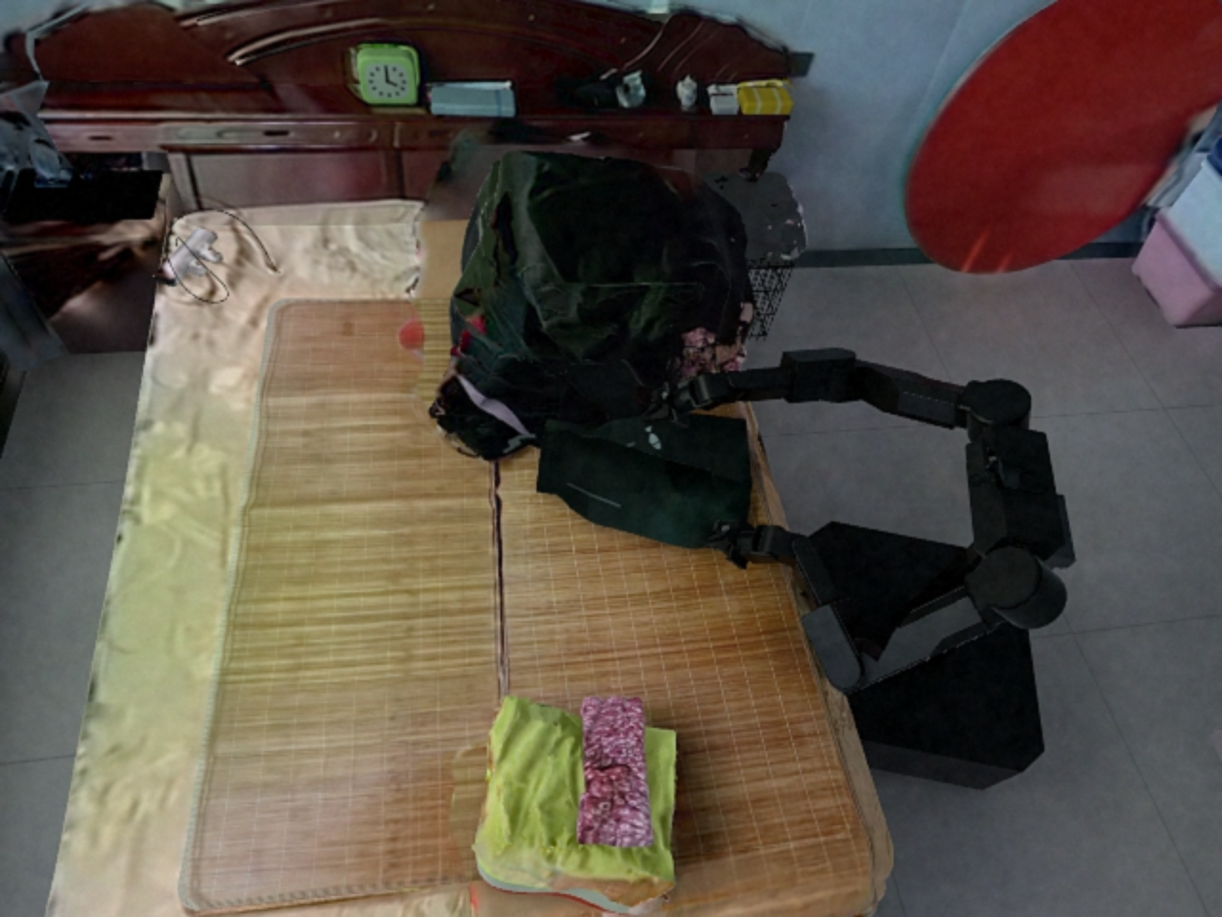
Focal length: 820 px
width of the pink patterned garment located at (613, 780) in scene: 0.12 m
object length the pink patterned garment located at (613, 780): 0.28 m
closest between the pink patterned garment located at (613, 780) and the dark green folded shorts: the pink patterned garment
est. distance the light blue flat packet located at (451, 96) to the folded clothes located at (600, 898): 2.02 m
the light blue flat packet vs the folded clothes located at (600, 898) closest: the folded clothes
